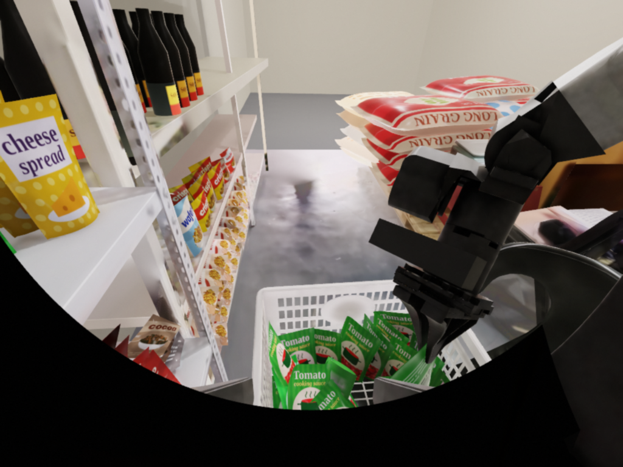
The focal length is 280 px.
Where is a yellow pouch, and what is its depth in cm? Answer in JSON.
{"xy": [41, 151], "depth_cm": 32.3}
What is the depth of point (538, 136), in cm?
21.3
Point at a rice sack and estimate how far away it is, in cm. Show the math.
Location: (418, 111)
Opposite edges: (365, 118), (499, 111)
Size in pixels = √((499 − 365)² + (118 − 111)²) = 134 px
True size ≈ 92.8 cm
Distance from the camera = focal length × true size ÷ size in pixels = 280 × 92.8 ÷ 134 = 193.9 cm
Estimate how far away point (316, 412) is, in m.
0.015
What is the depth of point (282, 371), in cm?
66.4
